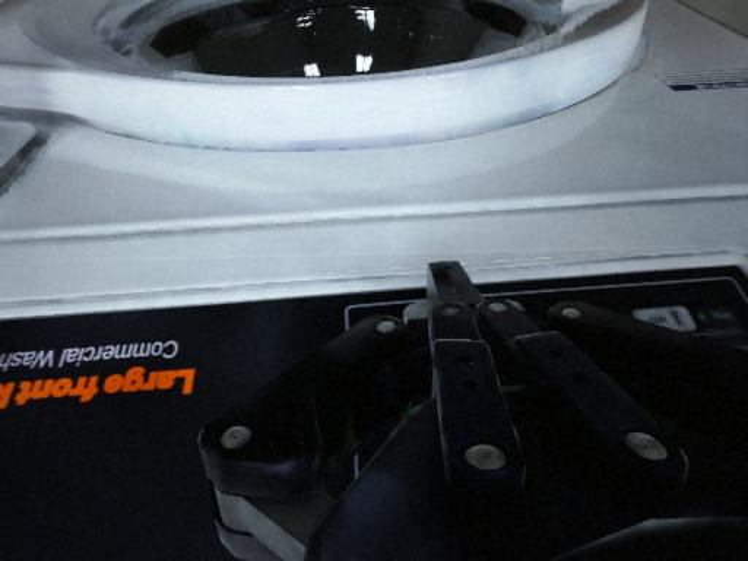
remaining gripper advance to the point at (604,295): 0.7 inches.
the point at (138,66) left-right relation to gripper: Left.
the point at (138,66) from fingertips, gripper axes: Left 6.5 inches; up 3.1 inches; forward 7.0 inches.
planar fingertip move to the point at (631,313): Right 3.2 inches; down 0.7 inches.
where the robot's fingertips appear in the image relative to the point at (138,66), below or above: Below.
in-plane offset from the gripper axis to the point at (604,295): Right 2.8 inches; down 0.5 inches.
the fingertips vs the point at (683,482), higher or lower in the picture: Higher.
